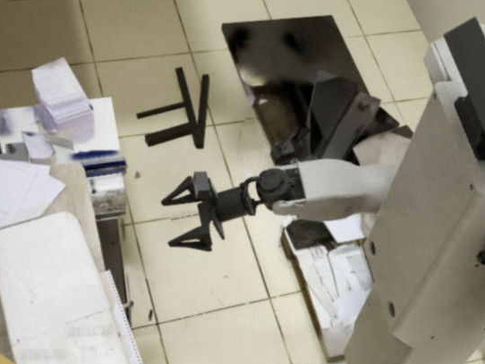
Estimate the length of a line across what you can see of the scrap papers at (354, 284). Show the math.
Physical size ≈ 16.0 cm
Edges: (327, 297), (369, 277)
Size in the image = √((369 − 327)² + (297 − 277)²) = 47 px
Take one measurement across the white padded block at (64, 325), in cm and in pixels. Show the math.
Physical size ≈ 19.5 cm
Edges: (10, 345), (111, 309)
Size in the image = √((111 − 10)² + (345 − 309)²) = 107 px
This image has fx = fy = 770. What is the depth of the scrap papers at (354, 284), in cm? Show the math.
Depth = focal length × physical size ÷ size in the image = 770 × 16.0 ÷ 47 = 262.1 cm
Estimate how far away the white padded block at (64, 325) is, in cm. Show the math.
Depth = focal length × physical size ÷ size in the image = 770 × 19.5 ÷ 107 = 140.3 cm
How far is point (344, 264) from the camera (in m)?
2.634
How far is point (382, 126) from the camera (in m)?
2.951
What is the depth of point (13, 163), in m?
1.729
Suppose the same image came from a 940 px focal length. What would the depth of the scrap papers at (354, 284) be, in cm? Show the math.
Depth = focal length × physical size ÷ size in the image = 940 × 16.0 ÷ 47 = 320.0 cm
